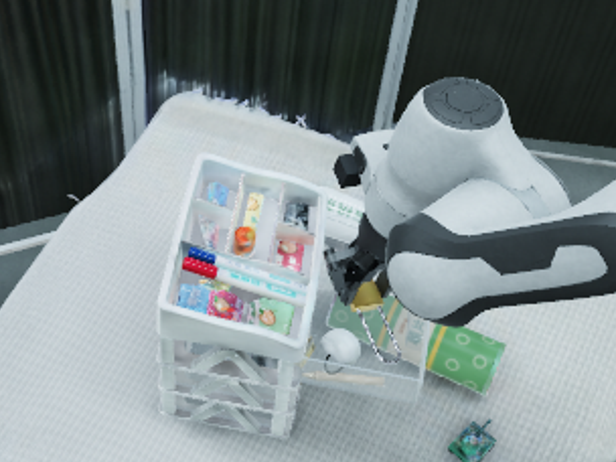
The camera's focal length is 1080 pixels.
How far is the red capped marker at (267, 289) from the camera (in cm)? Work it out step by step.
Real size ≈ 10.1 cm
Endpoints: (217, 273), (305, 302)
Size in the image = sqrt((305 - 217)^2 + (302 - 273)^2) = 93 px
Depth = focal length * real size / size in the image = 1080 * 10.1 / 93 = 117.3 cm
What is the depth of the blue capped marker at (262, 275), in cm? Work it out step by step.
Real size ≈ 10.7 cm
Endpoints: (214, 260), (307, 290)
Size in the image = sqrt((307 - 214)^2 + (290 - 260)^2) = 98 px
Depth = focal length * real size / size in the image = 1080 * 10.7 / 98 = 117.9 cm
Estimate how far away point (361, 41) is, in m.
2.159
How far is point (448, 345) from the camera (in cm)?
127.8
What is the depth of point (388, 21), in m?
2.144
